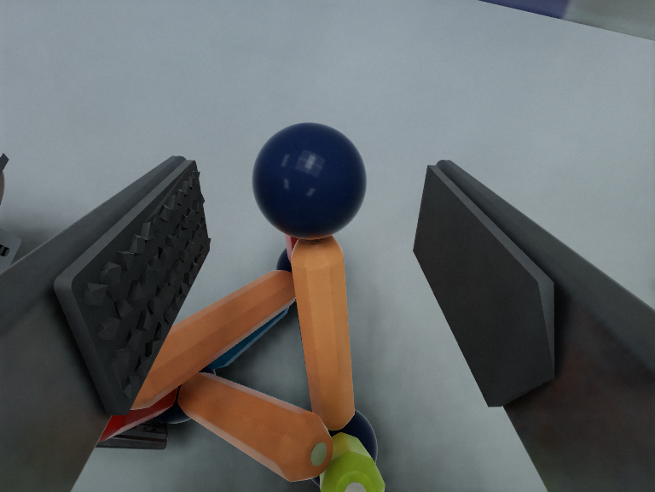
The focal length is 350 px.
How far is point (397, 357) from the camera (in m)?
0.182
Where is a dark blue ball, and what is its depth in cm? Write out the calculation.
Position in the image: (298, 166)
Endpoints: (309, 122), (309, 238)
Apparent size = 238 - 122 = 116 px
Actual size ≈ 3.2 cm
Distance from the camera = focal length × actual size / apparent size = 350 × 3.2 / 116 = 9.7 cm
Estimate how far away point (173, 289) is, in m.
0.070
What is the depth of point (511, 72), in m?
0.233
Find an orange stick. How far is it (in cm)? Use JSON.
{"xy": [327, 276], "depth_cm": 10.9}
